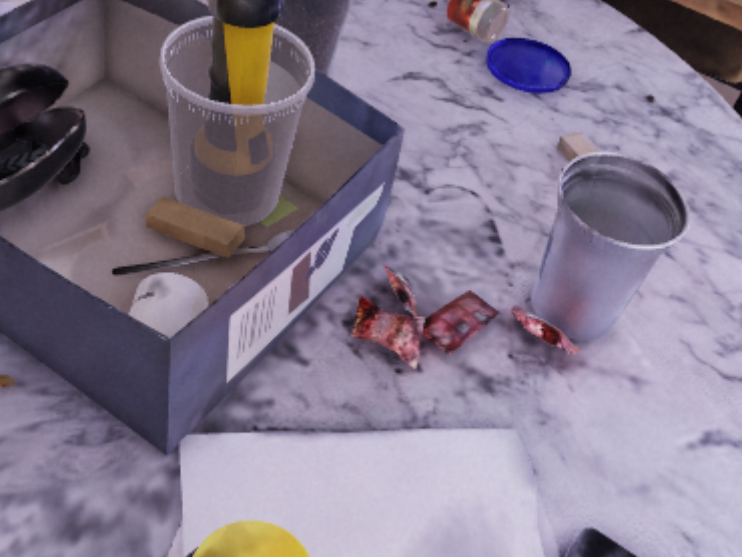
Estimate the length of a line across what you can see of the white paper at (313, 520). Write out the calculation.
Real span ~ 22.9 cm
Endpoints: (182, 520), (536, 520)
Span in pixels = 536 - 182 = 354 px
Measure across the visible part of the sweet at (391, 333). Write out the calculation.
Real span ~ 5.1 cm
Endpoints: (355, 322), (421, 343)
Span in pixels = sqrt((421 - 355)**2 + (343 - 322)**2) = 69 px
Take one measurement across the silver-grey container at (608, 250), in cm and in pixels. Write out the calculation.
Real span ~ 7.9 cm
Endpoints: (557, 210), (644, 278)
Span in pixels = sqrt((644 - 557)**2 + (278 - 210)**2) = 110 px
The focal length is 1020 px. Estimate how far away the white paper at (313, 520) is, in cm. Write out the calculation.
Depth = focal length * real span / span in pixels = 1020 * 22.9 / 354 = 66.0 cm
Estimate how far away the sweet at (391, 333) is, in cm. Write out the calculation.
Depth = focal length * real span / span in pixels = 1020 * 5.1 / 69 = 75.4 cm
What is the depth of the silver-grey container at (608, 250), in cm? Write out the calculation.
Depth = focal length * real span / span in pixels = 1020 * 7.9 / 110 = 73.3 cm
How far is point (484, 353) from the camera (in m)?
0.76
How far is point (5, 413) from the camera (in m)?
0.68
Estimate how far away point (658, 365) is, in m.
0.78
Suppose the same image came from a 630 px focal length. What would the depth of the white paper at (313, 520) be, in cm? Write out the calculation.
Depth = focal length * real span / span in pixels = 630 * 22.9 / 354 = 40.8 cm
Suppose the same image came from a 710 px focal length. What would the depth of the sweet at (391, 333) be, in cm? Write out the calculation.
Depth = focal length * real span / span in pixels = 710 * 5.1 / 69 = 52.5 cm
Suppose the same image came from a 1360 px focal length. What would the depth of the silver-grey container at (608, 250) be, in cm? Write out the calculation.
Depth = focal length * real span / span in pixels = 1360 * 7.9 / 110 = 97.7 cm
